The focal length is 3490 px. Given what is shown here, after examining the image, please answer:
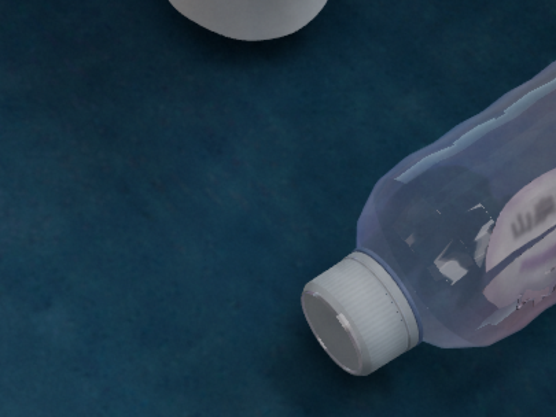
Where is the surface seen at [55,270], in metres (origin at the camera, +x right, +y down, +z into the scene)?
(-0.064, 0.018, 0.997)

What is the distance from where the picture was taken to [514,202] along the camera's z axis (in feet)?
3.095

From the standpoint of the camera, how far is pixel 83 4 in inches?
41.18

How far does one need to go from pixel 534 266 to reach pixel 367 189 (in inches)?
3.22

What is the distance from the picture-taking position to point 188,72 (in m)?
1.033

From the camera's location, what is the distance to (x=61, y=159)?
1017mm

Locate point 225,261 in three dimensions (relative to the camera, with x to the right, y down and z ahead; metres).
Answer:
(-0.015, 0.015, 0.999)

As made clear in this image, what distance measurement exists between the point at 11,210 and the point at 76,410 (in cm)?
6.9

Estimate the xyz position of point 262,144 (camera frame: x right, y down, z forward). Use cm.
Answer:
(-0.4, -1.9, 102.0)

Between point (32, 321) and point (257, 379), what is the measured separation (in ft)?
0.218

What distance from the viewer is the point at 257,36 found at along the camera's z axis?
101.8 centimetres

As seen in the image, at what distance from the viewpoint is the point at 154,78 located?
103.2 centimetres

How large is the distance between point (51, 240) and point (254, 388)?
0.076m

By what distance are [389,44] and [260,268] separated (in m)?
0.087

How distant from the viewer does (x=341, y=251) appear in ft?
3.285

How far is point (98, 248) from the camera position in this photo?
1001mm

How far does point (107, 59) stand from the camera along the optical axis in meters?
1.035

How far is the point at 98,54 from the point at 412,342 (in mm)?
148
